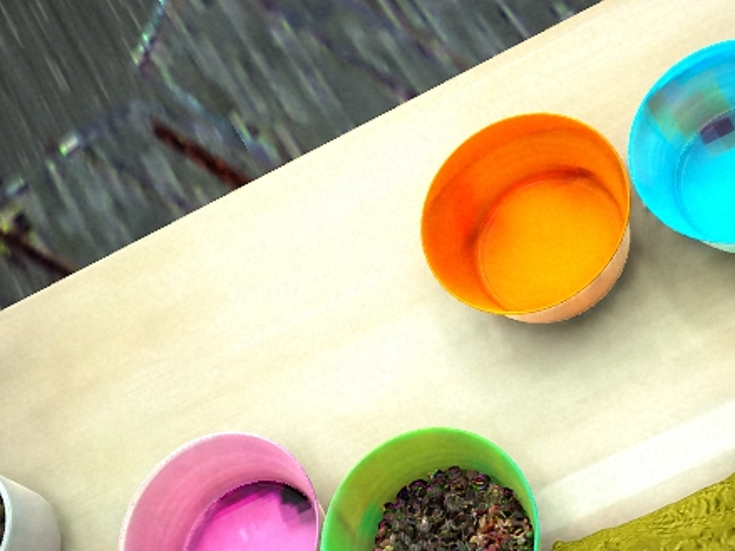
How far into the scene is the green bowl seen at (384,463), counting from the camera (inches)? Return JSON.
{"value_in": 33.1}
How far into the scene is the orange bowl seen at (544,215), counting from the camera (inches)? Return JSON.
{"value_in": 35.4}
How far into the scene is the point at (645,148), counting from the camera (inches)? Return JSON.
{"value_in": 33.4}
